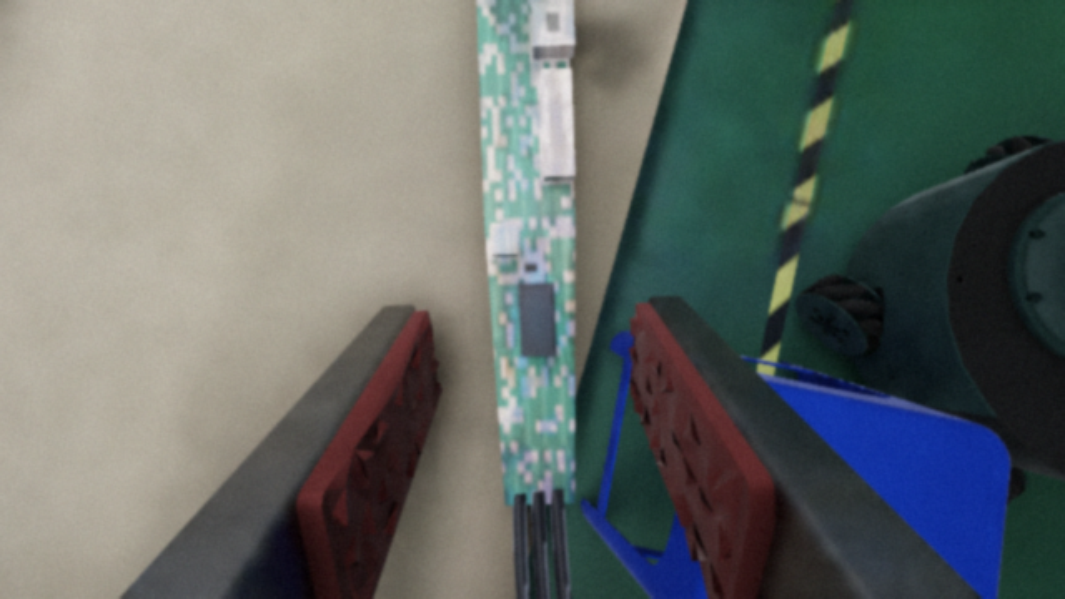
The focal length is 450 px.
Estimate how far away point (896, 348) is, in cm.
70.3
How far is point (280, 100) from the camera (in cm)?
8.2
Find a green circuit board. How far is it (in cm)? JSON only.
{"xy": [544, 328], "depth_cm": 7.1}
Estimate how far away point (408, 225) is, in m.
0.080
